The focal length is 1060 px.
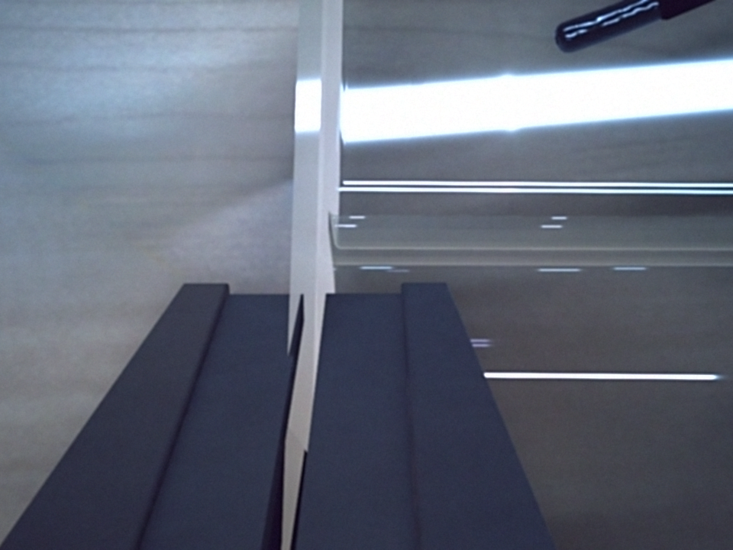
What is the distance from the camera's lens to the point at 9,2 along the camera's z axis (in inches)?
6.49

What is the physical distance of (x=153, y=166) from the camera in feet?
0.512

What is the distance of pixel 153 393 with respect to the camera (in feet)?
0.274

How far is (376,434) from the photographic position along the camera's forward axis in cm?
7.9

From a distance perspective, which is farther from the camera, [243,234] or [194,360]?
[243,234]

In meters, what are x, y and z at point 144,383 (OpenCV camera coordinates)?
(-0.018, 0.009, 0.085)

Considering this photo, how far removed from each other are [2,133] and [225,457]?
99 mm

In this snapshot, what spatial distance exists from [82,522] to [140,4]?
0.115 meters

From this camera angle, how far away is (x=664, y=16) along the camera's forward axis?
0.128 meters

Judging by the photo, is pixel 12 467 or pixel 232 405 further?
pixel 12 467

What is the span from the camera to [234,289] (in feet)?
0.493

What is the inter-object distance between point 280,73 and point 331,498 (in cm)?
10.1

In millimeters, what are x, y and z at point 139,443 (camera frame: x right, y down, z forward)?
(-16, 12, 76)

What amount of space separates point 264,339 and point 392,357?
0.012 meters

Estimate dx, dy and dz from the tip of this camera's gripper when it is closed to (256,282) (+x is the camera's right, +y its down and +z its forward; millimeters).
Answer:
(-11, -11, 43)

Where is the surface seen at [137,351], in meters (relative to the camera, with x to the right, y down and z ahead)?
(-0.020, 0.007, 0.091)

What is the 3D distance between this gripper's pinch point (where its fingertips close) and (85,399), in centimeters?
5.1

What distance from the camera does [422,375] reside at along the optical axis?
86 mm

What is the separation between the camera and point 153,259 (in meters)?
0.152

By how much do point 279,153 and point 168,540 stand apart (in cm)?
9.6

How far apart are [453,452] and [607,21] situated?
0.072 m

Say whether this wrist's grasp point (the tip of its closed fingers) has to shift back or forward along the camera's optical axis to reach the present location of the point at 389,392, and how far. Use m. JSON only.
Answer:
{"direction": "back", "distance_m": 0.022}

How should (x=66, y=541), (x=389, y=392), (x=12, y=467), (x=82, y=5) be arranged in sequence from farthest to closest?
1. (x=82, y=5)
2. (x=12, y=467)
3. (x=389, y=392)
4. (x=66, y=541)

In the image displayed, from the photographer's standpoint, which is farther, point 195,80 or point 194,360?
point 195,80

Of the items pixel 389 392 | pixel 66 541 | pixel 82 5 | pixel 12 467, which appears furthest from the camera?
pixel 82 5

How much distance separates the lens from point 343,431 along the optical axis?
0.079m
